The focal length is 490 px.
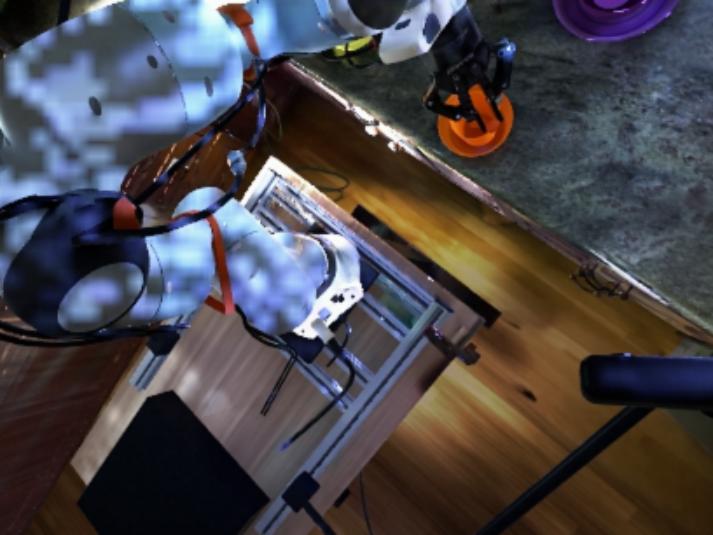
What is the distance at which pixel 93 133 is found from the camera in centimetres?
32.5

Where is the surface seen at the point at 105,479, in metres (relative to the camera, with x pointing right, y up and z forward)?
(-0.603, -0.510, 1.137)

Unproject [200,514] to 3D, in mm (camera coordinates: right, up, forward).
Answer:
(-342, -539, 1044)

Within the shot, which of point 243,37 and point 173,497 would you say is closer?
point 243,37

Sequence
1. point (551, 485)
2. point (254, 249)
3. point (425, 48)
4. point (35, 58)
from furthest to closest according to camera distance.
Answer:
point (254, 249), point (425, 48), point (551, 485), point (35, 58)

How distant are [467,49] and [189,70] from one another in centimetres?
38.1

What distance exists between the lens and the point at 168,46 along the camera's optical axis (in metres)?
0.343

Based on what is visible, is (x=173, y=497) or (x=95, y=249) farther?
(x=173, y=497)

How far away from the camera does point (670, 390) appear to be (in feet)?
1.072

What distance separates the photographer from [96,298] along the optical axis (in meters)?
0.340

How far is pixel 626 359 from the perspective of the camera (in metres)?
0.344

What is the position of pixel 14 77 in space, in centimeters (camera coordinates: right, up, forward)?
(-22.1, 12.2, 30.1)

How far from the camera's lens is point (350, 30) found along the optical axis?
51.0 centimetres

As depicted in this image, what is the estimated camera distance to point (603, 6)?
78.3 cm

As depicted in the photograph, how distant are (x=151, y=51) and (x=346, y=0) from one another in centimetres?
22.3

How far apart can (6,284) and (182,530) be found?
0.942 meters

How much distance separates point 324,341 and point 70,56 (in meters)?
0.734

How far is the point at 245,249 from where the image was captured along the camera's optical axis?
643 millimetres

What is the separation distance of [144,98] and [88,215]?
9.2 centimetres

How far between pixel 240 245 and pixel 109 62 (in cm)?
34.3

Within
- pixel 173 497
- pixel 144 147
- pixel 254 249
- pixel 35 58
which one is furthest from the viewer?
pixel 173 497

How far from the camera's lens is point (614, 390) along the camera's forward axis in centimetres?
33.7

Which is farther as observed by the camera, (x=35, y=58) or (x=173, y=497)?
(x=173, y=497)
